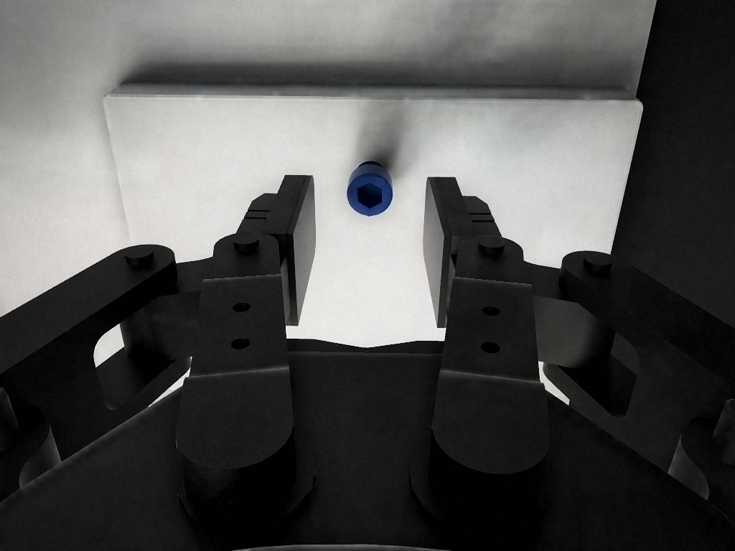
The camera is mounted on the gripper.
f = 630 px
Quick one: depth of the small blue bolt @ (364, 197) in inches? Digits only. 6.9
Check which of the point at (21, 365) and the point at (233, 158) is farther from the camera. point at (233, 158)
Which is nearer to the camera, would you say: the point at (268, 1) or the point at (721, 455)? point at (721, 455)
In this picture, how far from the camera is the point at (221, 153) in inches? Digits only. 7.1
